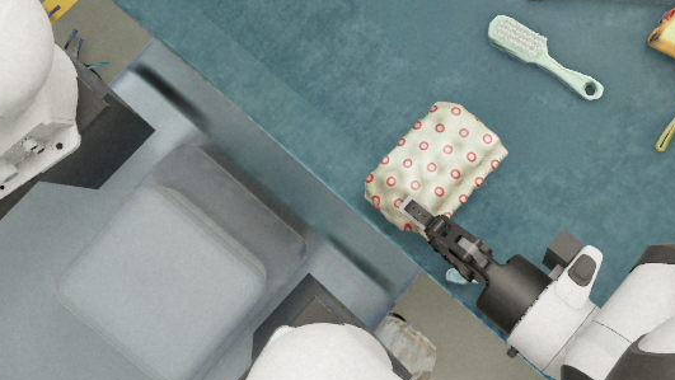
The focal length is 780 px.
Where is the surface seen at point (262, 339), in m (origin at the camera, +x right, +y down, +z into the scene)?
(-0.111, 0.223, 1.162)

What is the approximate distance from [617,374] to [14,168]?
0.71m

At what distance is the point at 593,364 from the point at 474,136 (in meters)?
0.29

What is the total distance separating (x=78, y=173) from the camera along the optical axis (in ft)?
3.67

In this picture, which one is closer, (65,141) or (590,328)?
(590,328)

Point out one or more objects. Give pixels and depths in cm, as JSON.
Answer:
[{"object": "red ring patterned packet", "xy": [427, 162], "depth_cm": 85.9}, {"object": "light green brush", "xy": [510, 41], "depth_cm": 94.8}]

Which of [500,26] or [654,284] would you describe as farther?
[500,26]

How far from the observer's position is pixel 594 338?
68.2 centimetres

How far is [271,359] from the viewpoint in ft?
1.85

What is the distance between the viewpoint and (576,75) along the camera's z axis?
3.179 feet

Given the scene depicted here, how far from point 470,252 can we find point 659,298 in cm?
18.2

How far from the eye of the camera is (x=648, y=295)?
2.206ft

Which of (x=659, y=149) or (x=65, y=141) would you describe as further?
(x=659, y=149)

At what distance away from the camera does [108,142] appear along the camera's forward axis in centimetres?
112.6

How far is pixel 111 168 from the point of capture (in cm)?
127.9

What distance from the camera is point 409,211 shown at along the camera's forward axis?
836 millimetres

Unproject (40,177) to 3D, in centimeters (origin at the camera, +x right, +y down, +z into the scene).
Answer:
(-34.5, -1.5, 90.5)

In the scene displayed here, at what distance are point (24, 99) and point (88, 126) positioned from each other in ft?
1.12
